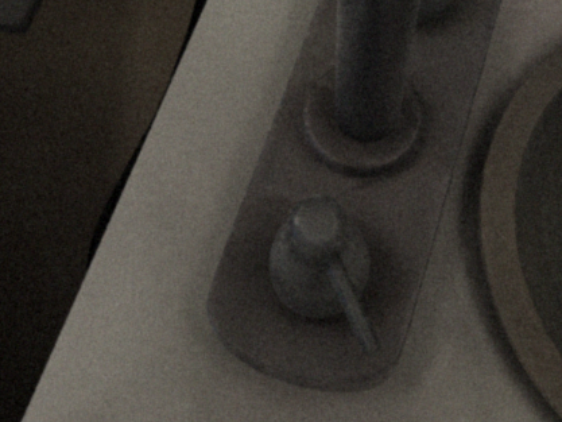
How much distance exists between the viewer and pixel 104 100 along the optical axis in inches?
50.93

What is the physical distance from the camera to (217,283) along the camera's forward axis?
9.87 inches

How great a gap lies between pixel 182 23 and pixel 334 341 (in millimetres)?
1151

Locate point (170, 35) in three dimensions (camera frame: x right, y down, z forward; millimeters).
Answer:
(-167, -269, 1328)

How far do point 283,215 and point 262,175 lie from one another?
14mm

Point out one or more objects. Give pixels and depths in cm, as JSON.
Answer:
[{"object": "tap knob", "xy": [328, 281], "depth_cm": 21.9}]

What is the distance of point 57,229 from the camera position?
1226 mm

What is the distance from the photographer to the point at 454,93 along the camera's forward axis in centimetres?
26.7

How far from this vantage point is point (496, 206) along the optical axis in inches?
10.26

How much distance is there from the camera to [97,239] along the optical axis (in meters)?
0.735

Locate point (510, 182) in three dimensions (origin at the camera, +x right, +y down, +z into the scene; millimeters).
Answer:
(71, -9, 263)

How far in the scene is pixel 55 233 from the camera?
1.224 m

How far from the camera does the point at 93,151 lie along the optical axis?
1.265 meters
